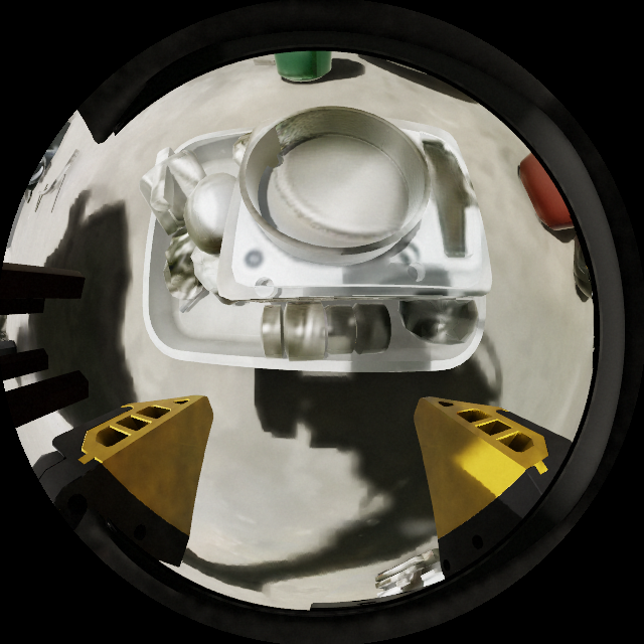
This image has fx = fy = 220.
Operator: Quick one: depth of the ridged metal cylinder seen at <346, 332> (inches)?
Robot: 5.0 in
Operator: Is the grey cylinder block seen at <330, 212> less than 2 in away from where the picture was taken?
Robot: No
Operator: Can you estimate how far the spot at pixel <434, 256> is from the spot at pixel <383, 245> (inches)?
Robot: 1.3 in
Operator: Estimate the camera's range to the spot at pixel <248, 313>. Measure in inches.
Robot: 6.5 in
